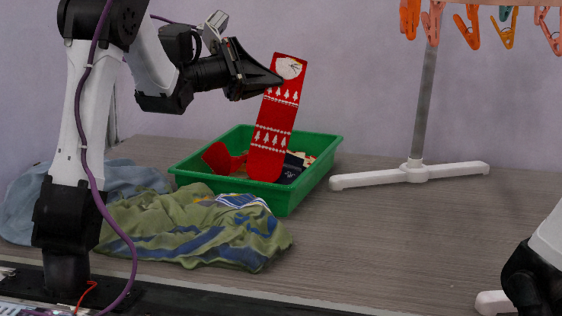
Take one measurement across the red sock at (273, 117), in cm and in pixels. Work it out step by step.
Actual size ≈ 6.7 cm
Endpoints: (258, 114), (293, 123)
Size in the image = √((293 - 258)² + (123 - 114)²) = 36 px
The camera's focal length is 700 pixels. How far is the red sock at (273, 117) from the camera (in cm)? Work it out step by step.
Depth = focal length × actual size / size in the image = 700 × 6.7 / 36 = 130.3 cm
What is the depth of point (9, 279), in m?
0.99
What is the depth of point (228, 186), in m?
1.25
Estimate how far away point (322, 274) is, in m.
1.04
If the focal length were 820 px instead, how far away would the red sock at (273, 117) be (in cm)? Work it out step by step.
Depth = focal length × actual size / size in the image = 820 × 6.7 / 36 = 152.6 cm
